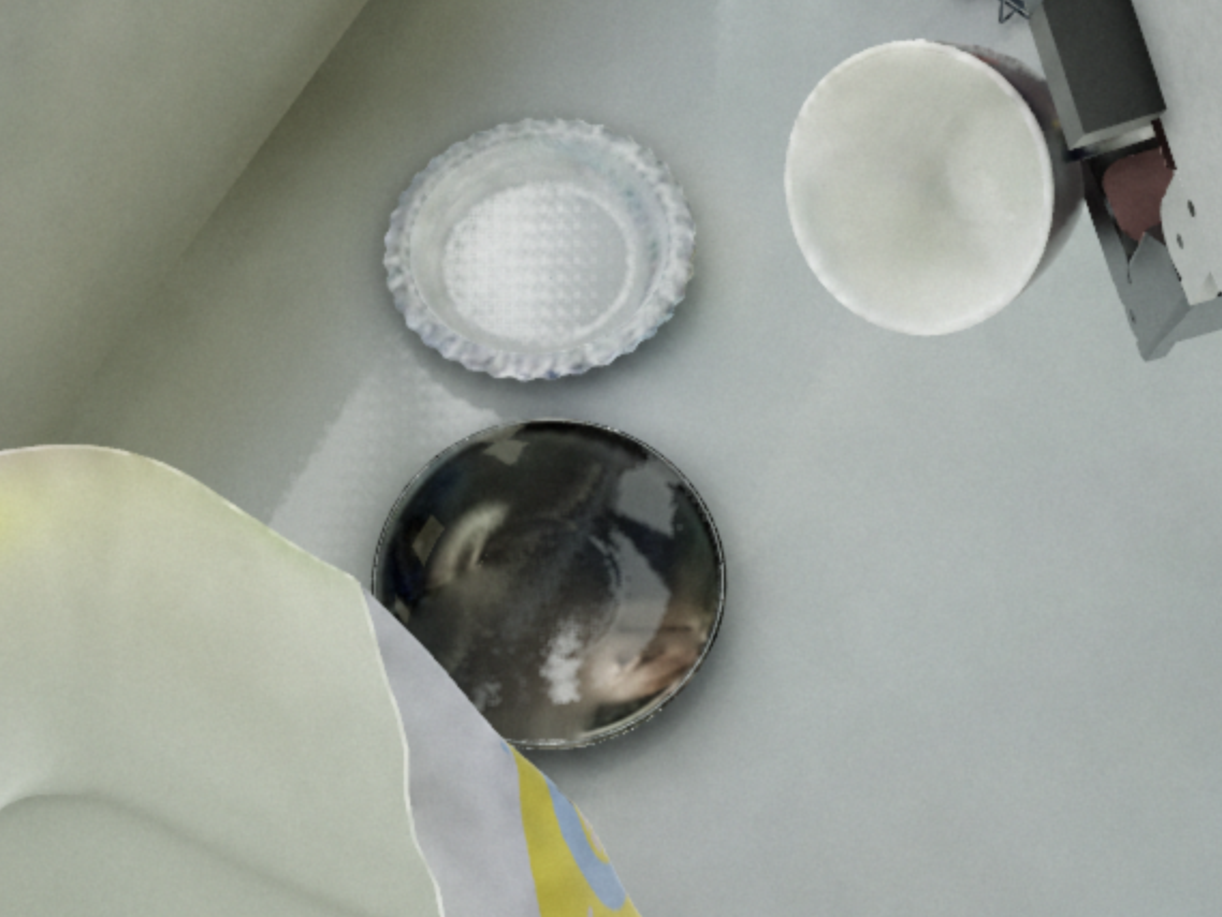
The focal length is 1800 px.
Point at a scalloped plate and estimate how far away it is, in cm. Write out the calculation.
Location: (522, 226)
Edges: (387, 249), (695, 249)
Apparent span = 695 - 387 = 308 px
Physical span ≈ 15.1 cm
Distance = focal length · physical span / apparent span = 1800 · 15.1 / 308 = 88.2 cm
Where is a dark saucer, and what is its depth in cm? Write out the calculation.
Location: (578, 565)
Edges: (447, 446), (676, 697)
Apparent span = √((676 - 447)² + (697 - 446)²) = 340 px
Physical span ≈ 15.7 cm
Distance = focal length · physical span / apparent span = 1800 · 15.7 / 340 = 83.1 cm
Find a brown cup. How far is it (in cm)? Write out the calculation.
Location: (937, 175)
Edges: (836, 298), (1024, 62)
Apparent span = √((1024 - 836)² + (298 - 62)²) = 302 px
Physical span ≈ 10.7 cm
Distance = focal length · physical span / apparent span = 1800 · 10.7 / 302 = 63.8 cm
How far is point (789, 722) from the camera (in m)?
0.78
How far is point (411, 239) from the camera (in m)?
0.90
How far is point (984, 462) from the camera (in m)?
0.83
